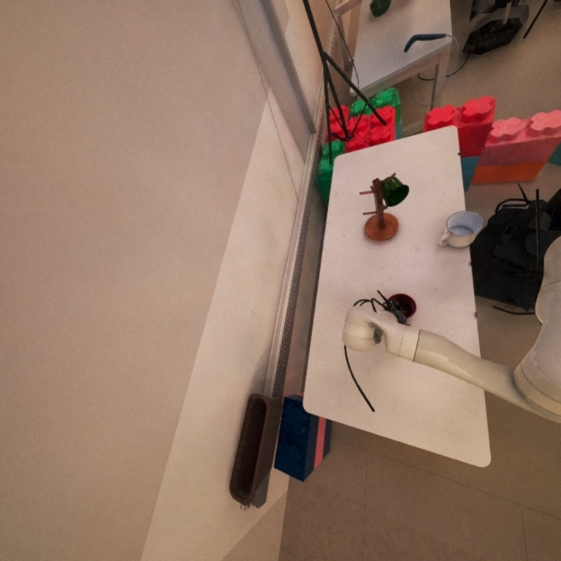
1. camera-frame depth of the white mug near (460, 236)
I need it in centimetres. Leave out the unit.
81.0
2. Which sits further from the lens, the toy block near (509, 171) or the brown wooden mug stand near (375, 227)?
toy block
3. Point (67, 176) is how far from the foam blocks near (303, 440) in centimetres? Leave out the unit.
119.8
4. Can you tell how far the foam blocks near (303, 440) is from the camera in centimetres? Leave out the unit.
98.7
